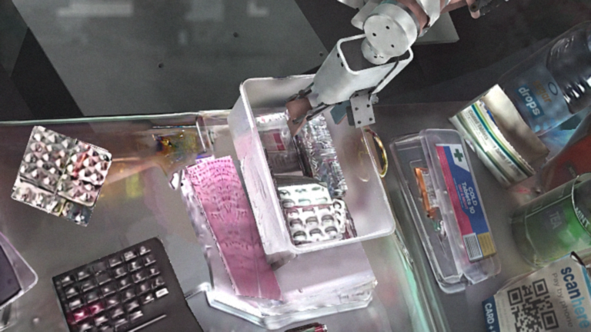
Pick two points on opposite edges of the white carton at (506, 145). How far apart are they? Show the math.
True size ~ 15.0 cm
Edge pixels: (471, 99), (531, 176)
Apparent size = sqrt((531 - 471)**2 + (176 - 99)**2) = 98 px
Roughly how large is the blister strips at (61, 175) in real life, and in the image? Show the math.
True size ~ 9.3 cm
Edge pixels: (21, 160), (100, 190)
Apparent size = sqrt((100 - 21)**2 + (190 - 160)**2) = 85 px
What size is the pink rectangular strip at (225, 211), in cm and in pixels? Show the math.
True size ~ 18.4 cm
Edge pixels: (207, 160), (258, 298)
Apparent size = sqrt((258 - 207)**2 + (298 - 160)**2) = 147 px
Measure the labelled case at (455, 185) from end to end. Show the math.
True size ~ 23.6 cm
Edge pixels: (440, 129), (482, 280)
Apparent size = sqrt((482 - 440)**2 + (280 - 129)**2) = 157 px
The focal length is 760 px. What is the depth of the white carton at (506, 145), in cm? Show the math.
Distance = focal length * true size / apparent size = 760 * 15.0 / 98 = 116.3 cm
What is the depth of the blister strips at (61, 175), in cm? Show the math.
Distance = focal length * true size / apparent size = 760 * 9.3 / 85 = 83.2 cm
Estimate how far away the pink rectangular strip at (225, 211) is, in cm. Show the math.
Distance = focal length * true size / apparent size = 760 * 18.4 / 147 = 95.1 cm
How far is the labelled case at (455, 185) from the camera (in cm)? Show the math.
Distance = focal length * true size / apparent size = 760 * 23.6 / 157 = 114.2 cm
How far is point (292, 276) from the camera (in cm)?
96.5
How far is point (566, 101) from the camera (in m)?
1.19
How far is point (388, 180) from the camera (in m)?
1.11
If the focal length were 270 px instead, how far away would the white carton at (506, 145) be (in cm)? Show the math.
Distance = focal length * true size / apparent size = 270 * 15.0 / 98 = 41.3 cm
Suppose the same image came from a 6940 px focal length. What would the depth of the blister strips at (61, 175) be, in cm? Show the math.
Distance = focal length * true size / apparent size = 6940 * 9.3 / 85 = 759.3 cm
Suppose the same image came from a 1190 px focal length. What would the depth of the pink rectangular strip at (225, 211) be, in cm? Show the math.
Distance = focal length * true size / apparent size = 1190 * 18.4 / 147 = 149.0 cm
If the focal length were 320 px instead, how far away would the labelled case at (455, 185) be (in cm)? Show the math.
Distance = focal length * true size / apparent size = 320 * 23.6 / 157 = 48.1 cm
